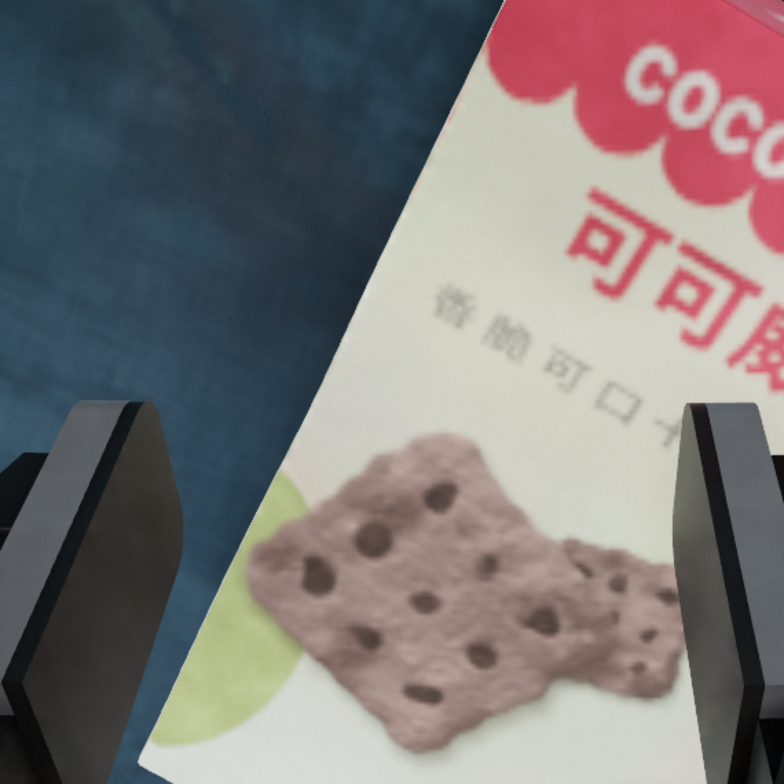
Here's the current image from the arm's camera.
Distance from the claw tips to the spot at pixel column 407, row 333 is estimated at 42 millimetres.
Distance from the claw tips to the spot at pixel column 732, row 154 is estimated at 57 millimetres.
